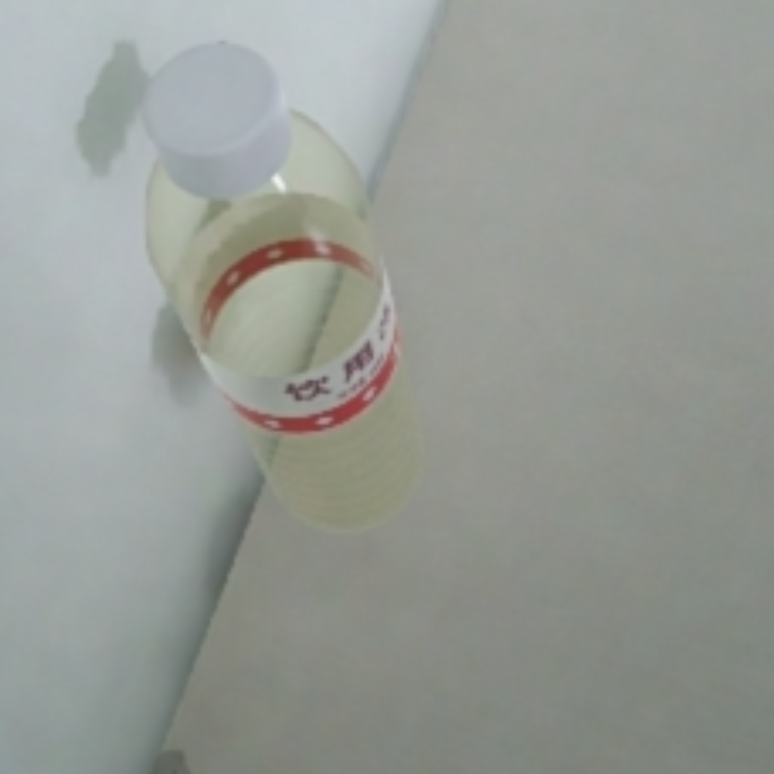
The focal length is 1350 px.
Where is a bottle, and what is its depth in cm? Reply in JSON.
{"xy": [232, 212], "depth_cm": 30.0}
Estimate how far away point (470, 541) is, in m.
0.447
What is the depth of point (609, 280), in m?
0.486
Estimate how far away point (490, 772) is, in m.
0.409
